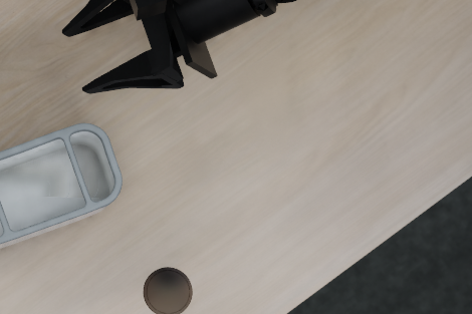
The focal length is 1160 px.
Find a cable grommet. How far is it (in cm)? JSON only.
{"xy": [168, 282], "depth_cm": 113.3}
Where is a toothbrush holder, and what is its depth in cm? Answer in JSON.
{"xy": [9, 186], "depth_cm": 112.5}
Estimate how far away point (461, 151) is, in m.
1.164
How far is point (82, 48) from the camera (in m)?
1.150
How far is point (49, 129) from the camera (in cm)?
114.2
